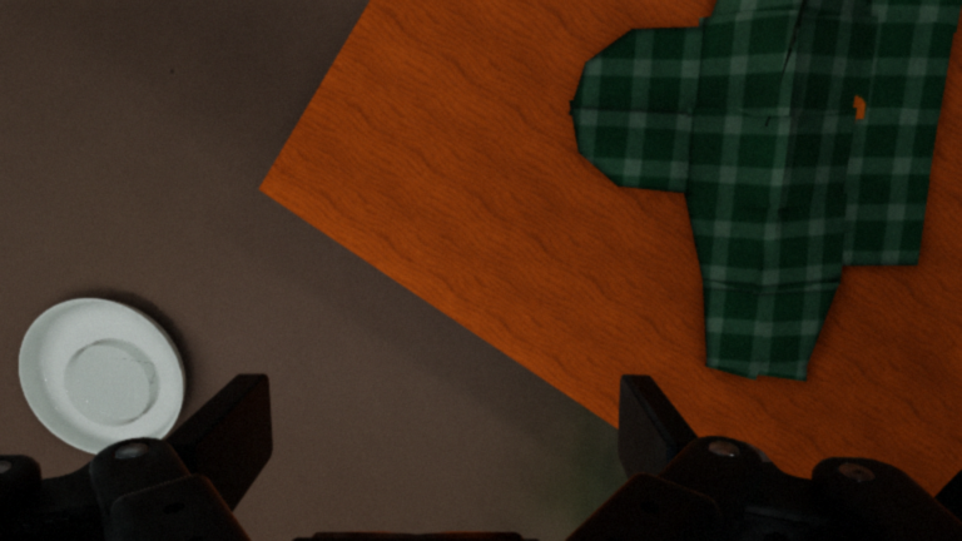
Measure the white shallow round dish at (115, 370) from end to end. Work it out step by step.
True span ~ 10.1 cm
Edge pixels: (79, 349), (144, 414)
Span in the image = sqrt((144 - 79)**2 + (414 - 349)**2) = 92 px
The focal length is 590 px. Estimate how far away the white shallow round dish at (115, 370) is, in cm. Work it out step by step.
Depth = focal length * true span / span in the image = 590 * 10.1 / 92 = 64.8 cm
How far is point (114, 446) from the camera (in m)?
0.100
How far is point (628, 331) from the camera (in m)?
0.543
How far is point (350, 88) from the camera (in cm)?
50.8
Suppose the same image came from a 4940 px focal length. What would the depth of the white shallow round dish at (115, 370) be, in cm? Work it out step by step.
Depth = focal length * true span / span in the image = 4940 * 10.1 / 92 = 542.3 cm
